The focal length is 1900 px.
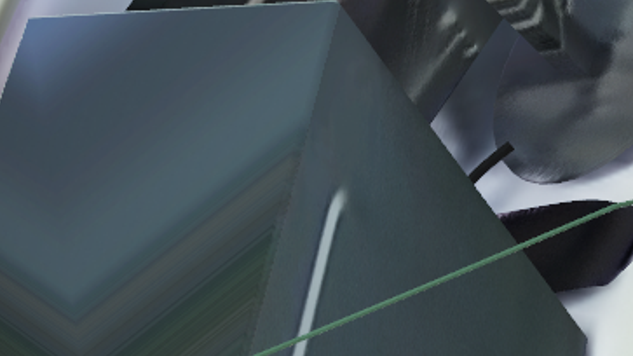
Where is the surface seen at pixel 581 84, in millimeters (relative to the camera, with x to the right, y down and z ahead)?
(179, -63, 1284)

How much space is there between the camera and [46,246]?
907mm

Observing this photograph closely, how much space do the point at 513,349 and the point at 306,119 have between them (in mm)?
274

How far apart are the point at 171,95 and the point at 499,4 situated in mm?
376

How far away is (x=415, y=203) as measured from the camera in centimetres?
97.9

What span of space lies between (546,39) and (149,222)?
1.479ft

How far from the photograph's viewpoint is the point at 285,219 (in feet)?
2.817

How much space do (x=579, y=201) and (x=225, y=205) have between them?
40.1cm

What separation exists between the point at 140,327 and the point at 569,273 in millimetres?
430

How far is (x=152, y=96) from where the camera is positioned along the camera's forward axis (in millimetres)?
926

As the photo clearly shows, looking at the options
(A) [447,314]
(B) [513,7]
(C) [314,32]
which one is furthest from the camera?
(B) [513,7]

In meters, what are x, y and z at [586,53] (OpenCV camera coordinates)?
(0.183, -0.084, 1.284)

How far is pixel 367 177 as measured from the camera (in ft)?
3.053

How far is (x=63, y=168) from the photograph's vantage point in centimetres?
92.8

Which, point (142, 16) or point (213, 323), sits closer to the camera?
point (213, 323)

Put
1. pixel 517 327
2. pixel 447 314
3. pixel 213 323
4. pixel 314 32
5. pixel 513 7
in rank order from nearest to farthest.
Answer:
pixel 213 323, pixel 314 32, pixel 447 314, pixel 517 327, pixel 513 7

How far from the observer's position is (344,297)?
90.9 centimetres

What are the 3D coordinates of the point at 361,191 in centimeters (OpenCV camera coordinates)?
(2.2, 0.6, 92.5)

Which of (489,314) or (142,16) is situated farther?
(489,314)

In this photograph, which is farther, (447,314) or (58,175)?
(447,314)

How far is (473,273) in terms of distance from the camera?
1043mm

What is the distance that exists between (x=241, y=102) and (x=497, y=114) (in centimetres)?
44.0

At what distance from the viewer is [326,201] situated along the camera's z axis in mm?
894
